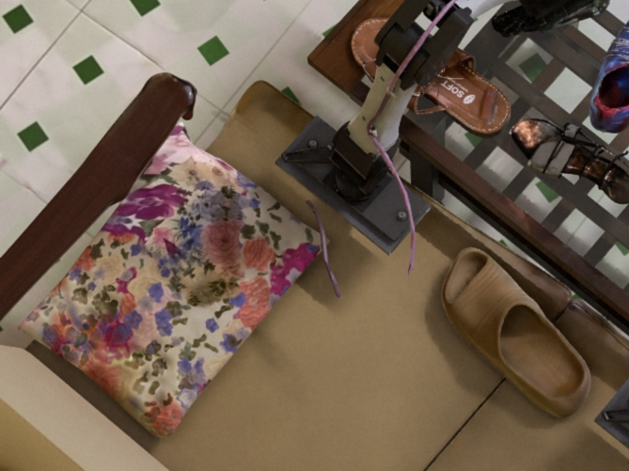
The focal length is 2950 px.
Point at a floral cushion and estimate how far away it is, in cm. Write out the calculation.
Pixel: (184, 221)
Endpoints: (95, 382), (253, 182)
Apparent span = √((253 - 95)² + (382 - 182)²) = 255 px
Physical span ≈ 38.4 cm
Distance from the camera = focal length · physical span / apparent span = 2950 · 38.4 / 255 = 444.2 cm
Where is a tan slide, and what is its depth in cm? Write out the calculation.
Pixel: (503, 330)
Endpoints: (449, 270), (582, 403)
Apparent span = √((582 - 449)² + (403 - 270)²) = 188 px
Physical span ≈ 28.6 cm
Distance from the camera = focal length · physical span / apparent span = 2950 · 28.6 / 188 = 448.8 cm
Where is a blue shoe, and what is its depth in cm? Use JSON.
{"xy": [621, 80], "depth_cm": 450.5}
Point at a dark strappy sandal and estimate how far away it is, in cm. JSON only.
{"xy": [559, 151], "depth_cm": 443.8}
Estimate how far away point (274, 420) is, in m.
4.44
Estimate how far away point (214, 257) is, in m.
4.44
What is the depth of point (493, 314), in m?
4.41
